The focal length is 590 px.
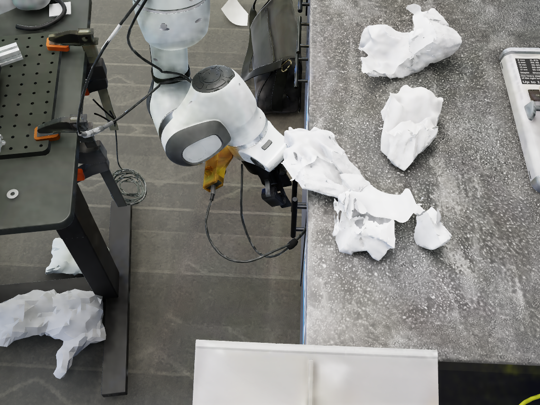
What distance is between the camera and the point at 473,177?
3.075ft

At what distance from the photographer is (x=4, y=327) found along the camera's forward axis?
1.632 meters

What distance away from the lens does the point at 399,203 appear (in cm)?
83.4

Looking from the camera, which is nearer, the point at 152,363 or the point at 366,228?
the point at 366,228

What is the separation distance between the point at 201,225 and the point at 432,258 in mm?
1137

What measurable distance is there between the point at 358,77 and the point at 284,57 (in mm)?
962

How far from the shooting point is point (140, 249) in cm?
184.5

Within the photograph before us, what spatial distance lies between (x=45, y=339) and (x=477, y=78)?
52.49 inches

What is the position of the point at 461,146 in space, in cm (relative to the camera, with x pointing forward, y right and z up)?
(97.3, 31.3, 9.2)

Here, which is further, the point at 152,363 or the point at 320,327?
the point at 152,363

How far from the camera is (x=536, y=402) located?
944 millimetres

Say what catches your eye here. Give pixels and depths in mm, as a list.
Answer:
- white crumpled paper (310, 149): 895 mm

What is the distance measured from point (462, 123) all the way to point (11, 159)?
2.512 feet

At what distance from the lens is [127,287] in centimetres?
174.3

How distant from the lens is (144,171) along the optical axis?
6.608ft

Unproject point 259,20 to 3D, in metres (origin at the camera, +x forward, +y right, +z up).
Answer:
(2.206, -0.040, 0.678)

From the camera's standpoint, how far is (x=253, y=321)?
1718 millimetres

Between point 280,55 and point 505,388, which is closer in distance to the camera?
point 505,388
